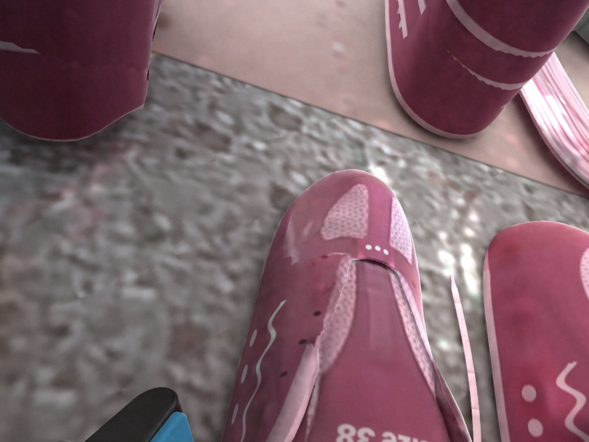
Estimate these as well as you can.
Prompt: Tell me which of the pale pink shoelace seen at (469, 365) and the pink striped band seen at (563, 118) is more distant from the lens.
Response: The pink striped band is the more distant one.

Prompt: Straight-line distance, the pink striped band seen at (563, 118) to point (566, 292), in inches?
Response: Roughly 10.0 inches.

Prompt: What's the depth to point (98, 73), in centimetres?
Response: It's roughly 20.0 centimetres from the lens.

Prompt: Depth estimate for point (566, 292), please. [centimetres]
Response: Estimated at 24.2 centimetres.

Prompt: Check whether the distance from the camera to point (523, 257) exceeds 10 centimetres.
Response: yes

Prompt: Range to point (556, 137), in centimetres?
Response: Roughly 39.2 centimetres.

